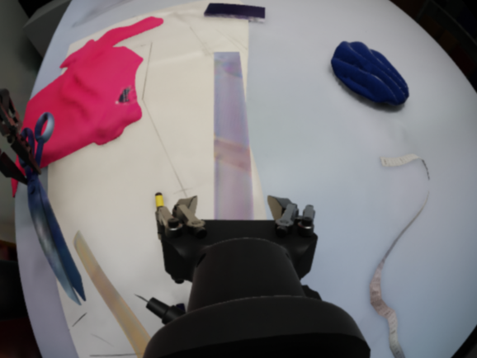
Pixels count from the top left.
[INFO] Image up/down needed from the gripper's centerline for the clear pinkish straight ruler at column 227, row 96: up
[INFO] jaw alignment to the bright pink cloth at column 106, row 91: 23.5 centimetres left / 16.3 centimetres up
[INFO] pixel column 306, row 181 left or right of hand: right
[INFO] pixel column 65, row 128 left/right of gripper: left
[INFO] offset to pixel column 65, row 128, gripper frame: 30.8 centimetres left / 9.7 centimetres up / 11.8 centimetres forward
